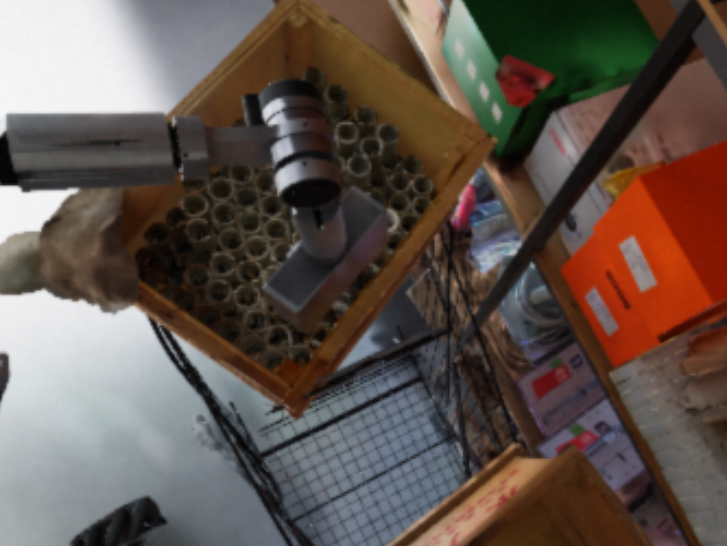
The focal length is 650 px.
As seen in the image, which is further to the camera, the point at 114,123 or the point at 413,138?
the point at 413,138

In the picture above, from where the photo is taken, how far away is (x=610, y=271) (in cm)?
74.6

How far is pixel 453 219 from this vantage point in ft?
4.426

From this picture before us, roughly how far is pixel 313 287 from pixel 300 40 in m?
0.364

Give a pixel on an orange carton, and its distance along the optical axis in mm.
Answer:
(682, 221), 607 mm

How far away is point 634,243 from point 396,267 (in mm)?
274

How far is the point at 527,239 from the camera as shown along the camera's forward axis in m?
0.879

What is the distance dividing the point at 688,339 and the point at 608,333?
0.337 feet

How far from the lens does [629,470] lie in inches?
45.79

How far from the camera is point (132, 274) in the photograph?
74.5 cm

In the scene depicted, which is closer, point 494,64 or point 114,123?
point 114,123

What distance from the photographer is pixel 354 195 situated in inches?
27.16

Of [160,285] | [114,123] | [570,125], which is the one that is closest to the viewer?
[114,123]

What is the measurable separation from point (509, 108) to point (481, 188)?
581mm

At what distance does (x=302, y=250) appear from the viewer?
0.672 m

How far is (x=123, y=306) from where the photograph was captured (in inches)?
28.96

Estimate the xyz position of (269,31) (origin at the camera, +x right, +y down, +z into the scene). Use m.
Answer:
(-0.105, -0.288, 0.835)

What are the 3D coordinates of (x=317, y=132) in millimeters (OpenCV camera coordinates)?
(-32, -110, 537)
